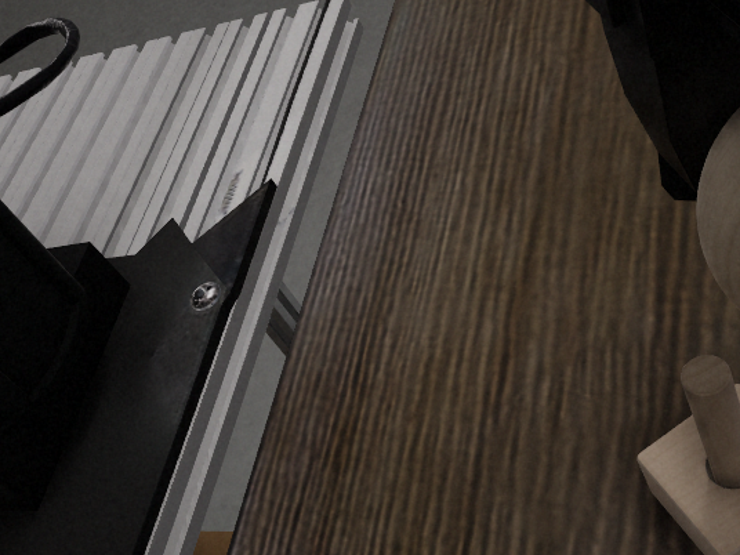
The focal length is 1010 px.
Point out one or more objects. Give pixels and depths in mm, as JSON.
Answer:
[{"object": "thin wooden peg", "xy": [721, 423], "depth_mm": 185}]

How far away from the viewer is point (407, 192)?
0.322 meters

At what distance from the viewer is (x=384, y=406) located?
0.272m

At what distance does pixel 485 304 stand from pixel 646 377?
0.174 ft

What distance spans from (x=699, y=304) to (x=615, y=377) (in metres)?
0.028

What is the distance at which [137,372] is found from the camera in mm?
323

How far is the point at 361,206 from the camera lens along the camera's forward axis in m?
0.327

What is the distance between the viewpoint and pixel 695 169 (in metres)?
0.153

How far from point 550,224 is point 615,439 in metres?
0.075

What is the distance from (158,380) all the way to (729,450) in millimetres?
184

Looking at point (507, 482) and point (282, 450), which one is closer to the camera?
point (507, 482)

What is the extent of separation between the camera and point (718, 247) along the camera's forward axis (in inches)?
5.32

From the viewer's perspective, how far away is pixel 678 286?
25.7cm

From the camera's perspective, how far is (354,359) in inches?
11.29

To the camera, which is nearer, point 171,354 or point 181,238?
point 171,354

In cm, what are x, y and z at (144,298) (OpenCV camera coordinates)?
(-7.7, 0.7, 34.5)

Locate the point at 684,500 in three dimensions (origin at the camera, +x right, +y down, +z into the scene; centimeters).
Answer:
(6.4, 4.6, 20.4)

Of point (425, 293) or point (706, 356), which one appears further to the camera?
point (425, 293)
